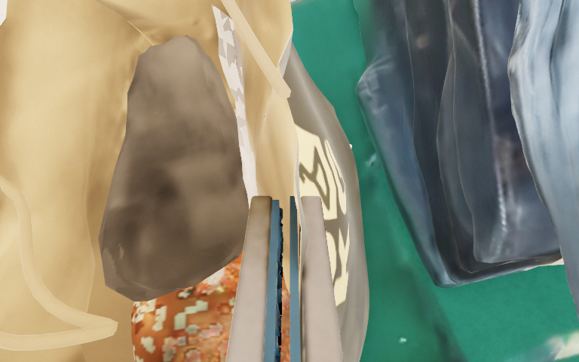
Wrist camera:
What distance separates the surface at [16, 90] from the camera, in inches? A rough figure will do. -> 5 inches
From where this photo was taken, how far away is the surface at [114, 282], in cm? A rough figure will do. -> 18 centimeters
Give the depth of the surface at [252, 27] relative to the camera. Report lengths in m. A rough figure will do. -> 0.12 meters
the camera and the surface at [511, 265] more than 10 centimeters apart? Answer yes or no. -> Yes
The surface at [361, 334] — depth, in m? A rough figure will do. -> 0.30 meters
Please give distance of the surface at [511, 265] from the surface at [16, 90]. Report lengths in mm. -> 349 millimeters
